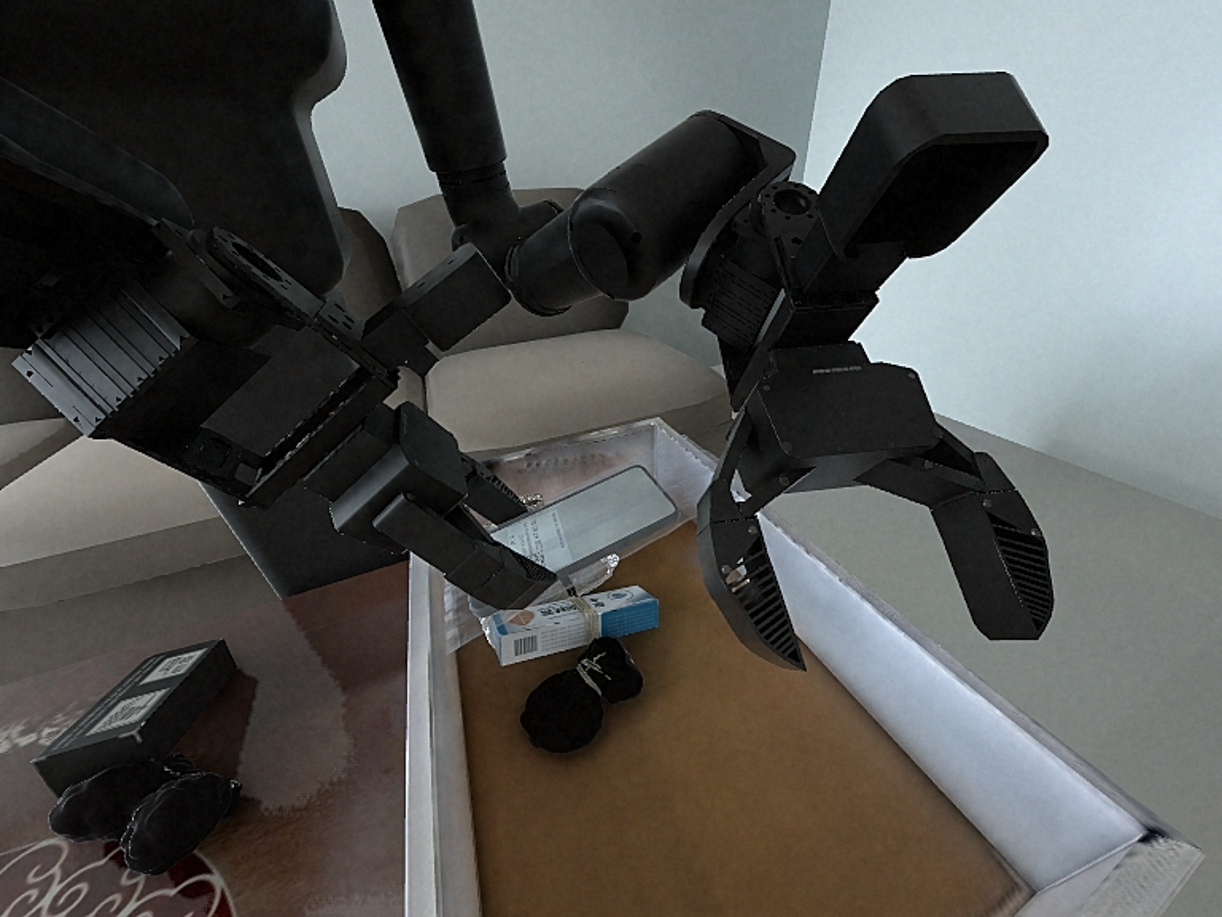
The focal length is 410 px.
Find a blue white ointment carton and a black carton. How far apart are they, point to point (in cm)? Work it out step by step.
Blue white ointment carton: at (535, 634), depth: about 33.9 cm
Black carton: at (159, 725), depth: about 31.2 cm
Offset across the image: about 28.3 cm
Depth offset = 33.9 - 31.2 = 2.7 cm
Distance = sqrt(offset across the image^2 + depth offset^2) = sqrt(28.3^2 + 2.7^2) = 28.4 cm
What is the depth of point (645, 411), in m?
1.099
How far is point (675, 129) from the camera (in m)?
0.277
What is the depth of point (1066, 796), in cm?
21.7
